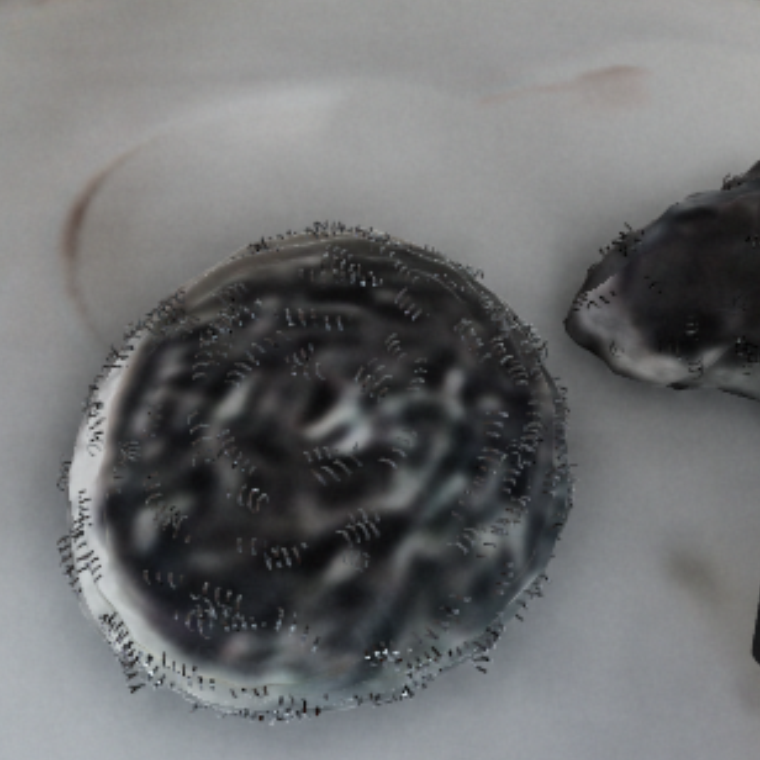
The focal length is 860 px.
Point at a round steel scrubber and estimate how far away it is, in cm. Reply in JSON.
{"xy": [225, 541], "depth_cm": 11.8}
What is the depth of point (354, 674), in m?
0.116
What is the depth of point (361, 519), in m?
0.118
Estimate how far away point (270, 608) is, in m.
0.115
